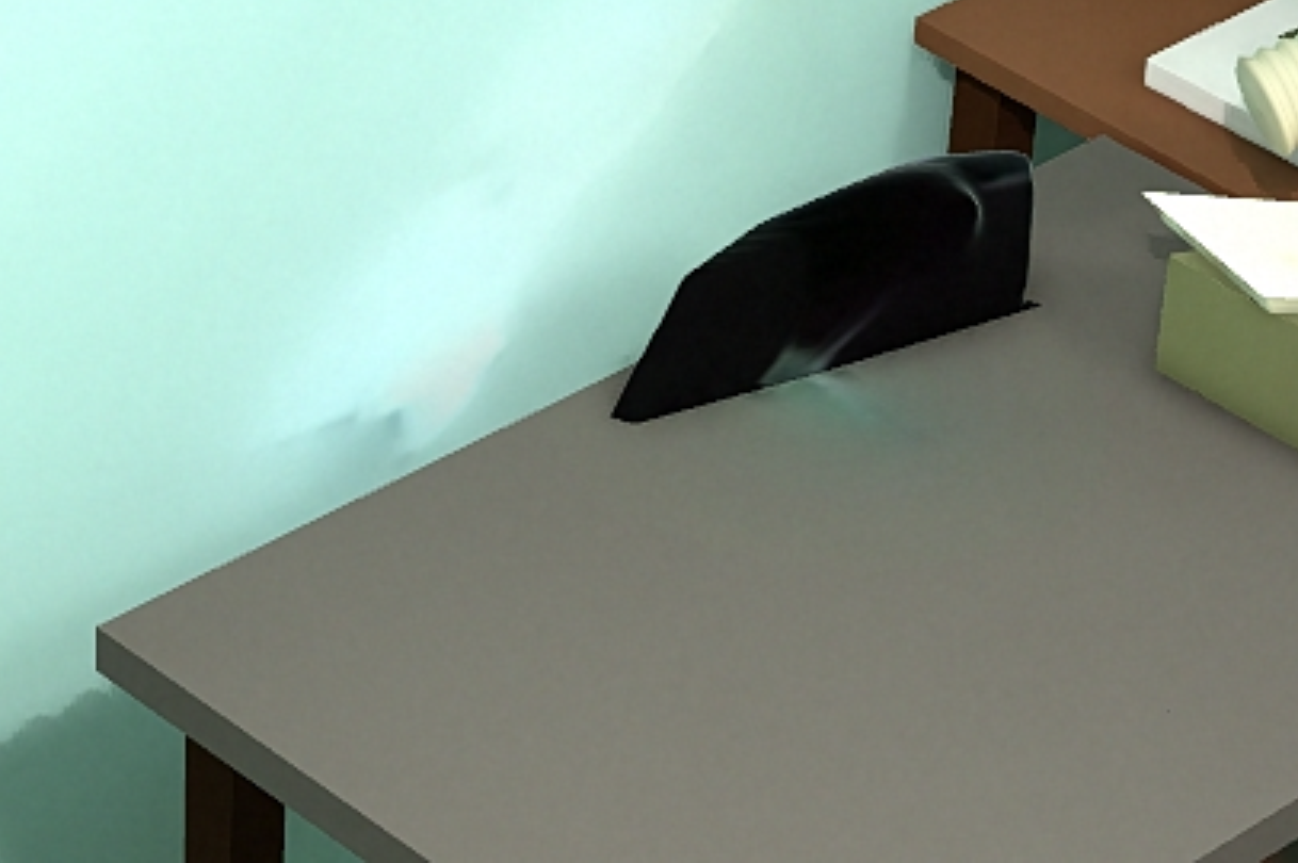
<question>Judging by the image, how wide do you think the black bag is?
(A) 0.7 feet (B) 0.3 feet</question>
<answer>(B) 0.3 feet</answer>
<question>What distance is the papers from the camera at?
(A) 10.7 feet (B) 16.9 feet</question>
<answer>(A) 10.7 feet</answer>
<question>So how far away from us is the black bag in this picture?
(A) 17.6 feet (B) 46.4 feet (C) 28.6 feet (D) 10.9 feet</question>
<answer>(D) 10.9 feet</answer>
<question>Judging from the image, how far is the papers at (1296, 273) from the black bag at (832, 273)?
(A) 0.2 feet (B) 0.9 feet (C) 0.1 feet (D) 0.4 feet</question>
<answer>(B) 0.9 feet</answer>
